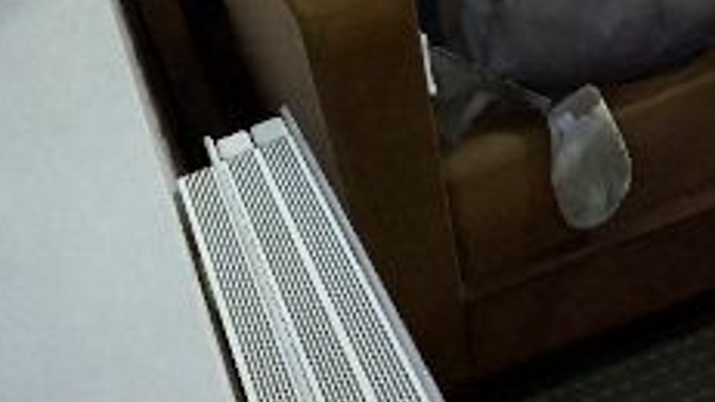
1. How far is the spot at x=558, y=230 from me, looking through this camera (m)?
Around 1.060 m.
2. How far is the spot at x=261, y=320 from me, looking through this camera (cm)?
Its depth is about 63.5 cm.
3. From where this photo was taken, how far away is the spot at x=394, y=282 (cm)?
Maybe 99.3 cm.
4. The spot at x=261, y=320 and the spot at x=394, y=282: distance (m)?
Roughly 0.375 m in a straight line.
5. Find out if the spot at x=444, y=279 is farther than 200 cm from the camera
No.
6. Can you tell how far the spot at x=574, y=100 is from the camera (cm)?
Looks like 92.7 cm.
